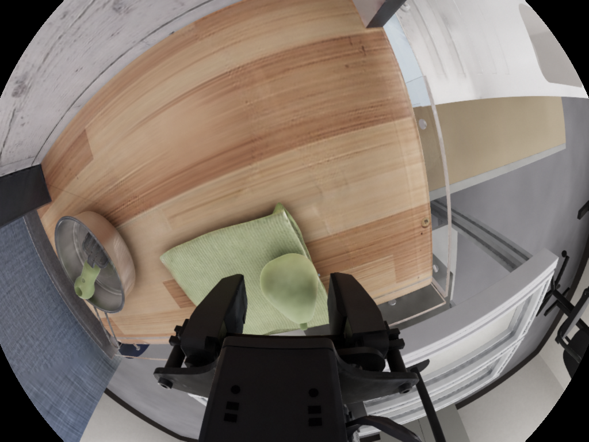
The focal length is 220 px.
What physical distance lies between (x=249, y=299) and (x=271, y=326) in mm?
33

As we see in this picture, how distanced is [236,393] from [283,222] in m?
0.10

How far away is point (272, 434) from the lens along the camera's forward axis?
0.085 feet

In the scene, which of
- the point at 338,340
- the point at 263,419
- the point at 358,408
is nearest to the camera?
the point at 263,419

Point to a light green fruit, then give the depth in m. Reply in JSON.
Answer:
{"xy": [293, 296], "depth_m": 0.113}

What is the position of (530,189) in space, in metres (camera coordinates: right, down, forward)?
(1.205, -0.160, 0.645)

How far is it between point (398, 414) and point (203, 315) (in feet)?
2.03

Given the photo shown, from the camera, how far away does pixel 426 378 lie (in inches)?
11.56

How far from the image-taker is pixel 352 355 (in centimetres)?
6.1

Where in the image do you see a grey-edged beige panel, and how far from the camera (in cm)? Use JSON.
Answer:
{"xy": [479, 179], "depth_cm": 20.6}

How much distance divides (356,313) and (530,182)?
1310 mm

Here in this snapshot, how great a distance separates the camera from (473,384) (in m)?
0.33

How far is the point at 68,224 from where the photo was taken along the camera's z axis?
127 mm

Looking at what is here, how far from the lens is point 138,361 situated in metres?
1.13

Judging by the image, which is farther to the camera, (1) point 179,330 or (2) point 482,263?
(2) point 482,263

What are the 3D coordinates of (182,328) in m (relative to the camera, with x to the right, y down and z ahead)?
(-0.048, 0.046, 0.077)

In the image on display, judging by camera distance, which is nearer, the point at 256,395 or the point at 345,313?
the point at 256,395

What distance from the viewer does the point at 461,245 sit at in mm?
750

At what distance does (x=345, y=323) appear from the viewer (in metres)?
0.08
